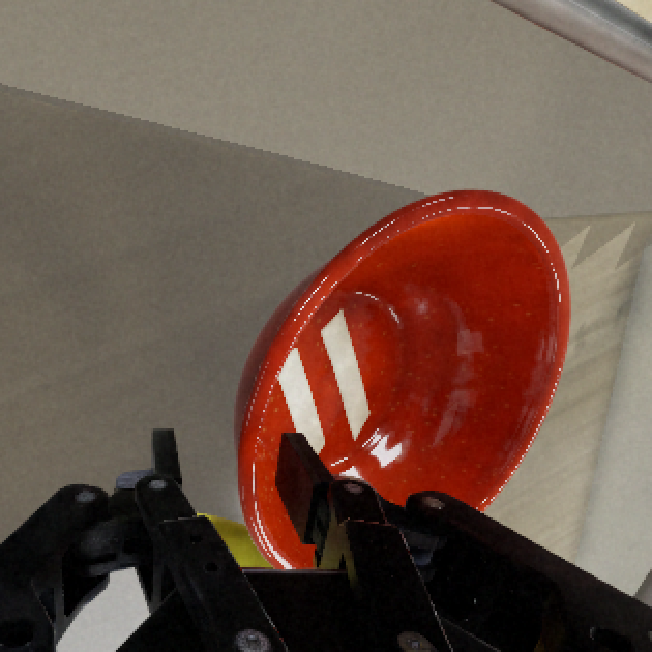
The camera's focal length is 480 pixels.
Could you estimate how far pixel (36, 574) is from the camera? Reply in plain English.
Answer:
Somewhere near 7.0 centimetres.
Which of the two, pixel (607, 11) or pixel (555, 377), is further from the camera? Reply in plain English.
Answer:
Pixel (555, 377) is the more distant one.
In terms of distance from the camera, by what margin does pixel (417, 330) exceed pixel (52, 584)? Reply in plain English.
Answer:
About 18.9 centimetres.
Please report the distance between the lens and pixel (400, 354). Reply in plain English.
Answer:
About 27.1 centimetres from the camera.
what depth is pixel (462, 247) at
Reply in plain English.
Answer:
The camera is 23.0 centimetres from pixel (462, 247).
